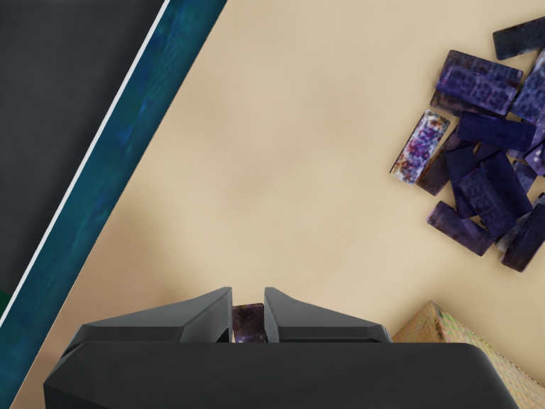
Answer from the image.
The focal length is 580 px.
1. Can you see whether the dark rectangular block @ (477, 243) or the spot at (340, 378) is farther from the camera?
The dark rectangular block @ (477, 243) is the more distant one.
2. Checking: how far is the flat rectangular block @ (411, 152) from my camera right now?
I'd estimate 218 millimeters.
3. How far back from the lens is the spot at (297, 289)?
Roughly 241 millimeters from the viewpoint.
